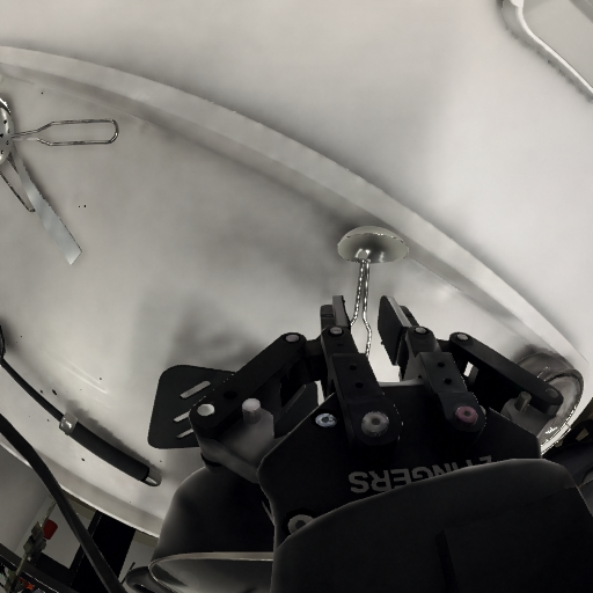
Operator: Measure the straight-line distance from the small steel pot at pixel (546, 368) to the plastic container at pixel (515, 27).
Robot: Approximately 234 mm.
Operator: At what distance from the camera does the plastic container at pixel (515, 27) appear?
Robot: Roughly 107 mm from the viewpoint.
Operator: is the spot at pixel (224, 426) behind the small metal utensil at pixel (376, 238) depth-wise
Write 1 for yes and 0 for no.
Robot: 0
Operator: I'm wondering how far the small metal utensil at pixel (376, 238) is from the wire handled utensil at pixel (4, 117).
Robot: Approximately 283 mm.
